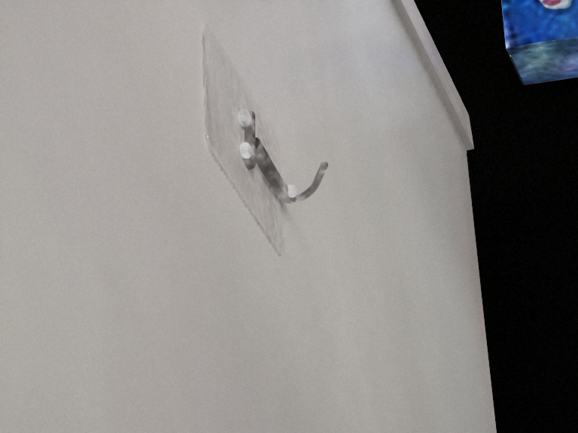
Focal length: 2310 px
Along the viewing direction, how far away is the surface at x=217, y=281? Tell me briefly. Looks like 0.551 m.
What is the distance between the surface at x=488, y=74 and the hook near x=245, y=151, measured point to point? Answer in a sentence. The distance is about 0.456 m.
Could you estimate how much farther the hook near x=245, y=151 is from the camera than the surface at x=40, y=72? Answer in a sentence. I'd say 0.134 m.
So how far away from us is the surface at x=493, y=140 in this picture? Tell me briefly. Close to 1.017 m.
